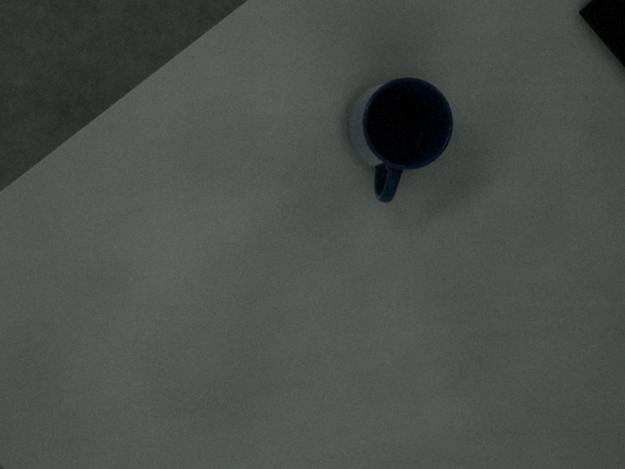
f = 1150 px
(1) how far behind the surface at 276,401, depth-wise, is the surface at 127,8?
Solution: The surface at 127,8 is farther by 26.2 inches.
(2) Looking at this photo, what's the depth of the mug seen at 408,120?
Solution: Around 43.0 inches.
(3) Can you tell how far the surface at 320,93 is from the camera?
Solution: Depth: 42.8 inches.
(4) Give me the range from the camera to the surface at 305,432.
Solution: Approximately 43.4 inches.
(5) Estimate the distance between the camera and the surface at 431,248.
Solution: Around 43.7 inches.
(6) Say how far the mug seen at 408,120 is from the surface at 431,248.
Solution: Approximately 4.9 inches.
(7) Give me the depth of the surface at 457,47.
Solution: The camera is 43.4 inches from the surface at 457,47.
